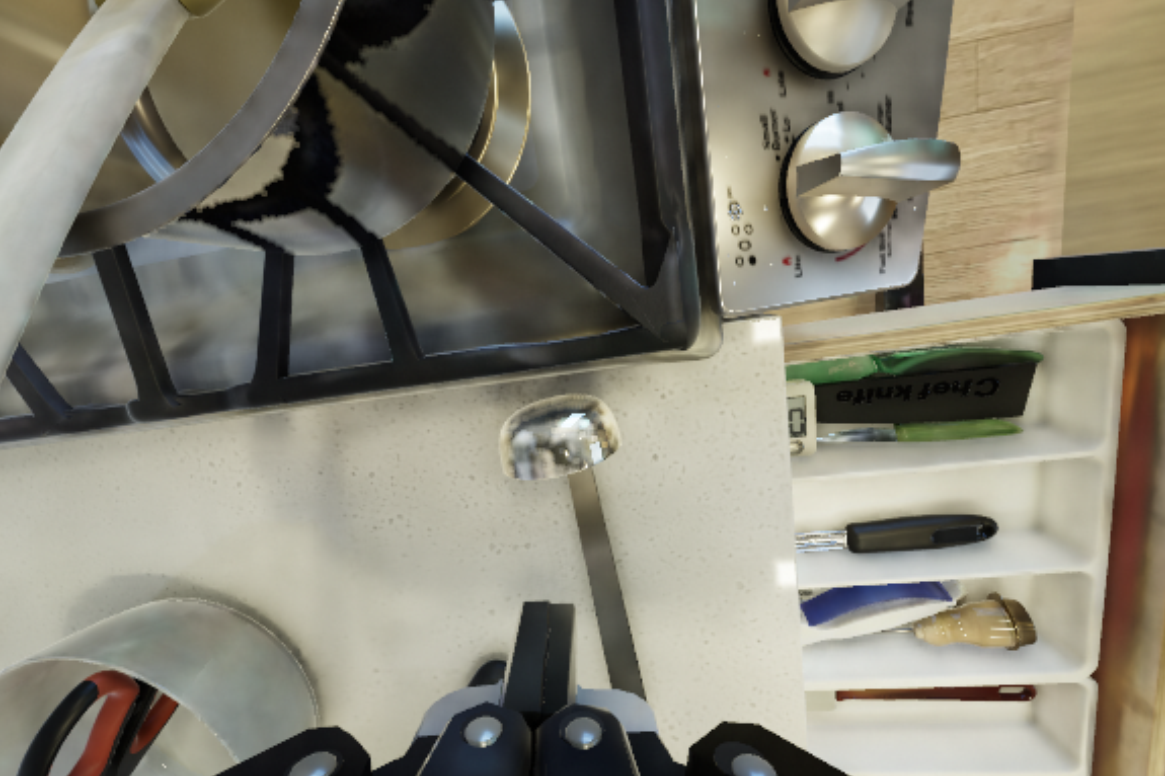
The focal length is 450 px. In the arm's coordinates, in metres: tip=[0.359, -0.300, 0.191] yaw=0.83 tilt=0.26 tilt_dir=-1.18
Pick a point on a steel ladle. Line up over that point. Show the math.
Steel ladle: at (568, 436)
Going straight down, the gripper lands at: (594, 441)
Offset right in the picture ≈ -0.007 m
Offset up in the picture ≈ 0.021 m
Picture right, in the arm's axes = (cos(yaw), sin(yaw)) = (cos(0.83), sin(0.83)) = (0.675, 0.738)
Picture up, in the arm's axes = (-sin(yaw), cos(yaw)) = (-0.738, 0.675)
Move = offset right × picture right + offset up × picture up = -0.007 × (0.675, 0.738) + 0.021 × (-0.738, 0.675) = (-0.020, 0.009) m
New position = tip + move = (0.359, -0.300) + (-0.020, 0.009) = (0.339, -0.291) m
Distance to move = √((-0.020)² + 0.009²) = 0.022 m
Lined up already (within 0.02 m)? 0.022 ≥ 0.02, so no
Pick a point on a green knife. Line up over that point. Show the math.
Green knife: at (979, 357)
Going straight down, the gripper lands at: (594, 441)
Offset right in the picture ≈ 0.285 m
Offset up in the picture ≈ 0.030 m
Picture right, in the arm's axes = (cos(yaw), sin(yaw)) = (cos(0.83), sin(0.83)) = (0.675, 0.738)
Picture up, in the arm's axes = (-sin(yaw), cos(yaw)) = (-0.738, 0.675)
Move = offset right × picture right + offset up × picture up = 0.285 × (0.675, 0.738) + 0.030 × (-0.738, 0.675) = (0.170, 0.231) m
New position = tip + move = (0.359, -0.300) + (0.170, 0.231) = (0.529, -0.069) m
Distance to move = √(0.170² + 0.231²) = 0.287 m
Lined up already (within 0.02 m)? 0.287 ≥ 0.02, so no
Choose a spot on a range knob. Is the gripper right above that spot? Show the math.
Range knob: at (860, 169)
Going straight down, the gripper lands at: (594, 441)
Offset right in the picture ≈ 0.095 m
Offset up in the picture ≈ 0.121 m
Picture right, in the arm's axes = (cos(yaw), sin(yaw)) = (cos(0.83), sin(0.83)) = (0.675, 0.738)
Picture up, in the arm's axes = (-sin(yaw), cos(yaw)) = (-0.738, 0.675)
Move = offset right × picture right + offset up × picture up = 0.095 × (0.675, 0.738) + 0.121 × (-0.738, 0.675) = (-0.025, 0.152) m
New position = tip + move = (0.359, -0.300) + (-0.025, 0.152) = (0.334, -0.148) m
Distance to move = √((-0.025)² + 0.152²) = 0.154 m
Lined up (within 0.02 m)? 0.154 ≥ 0.02, so no
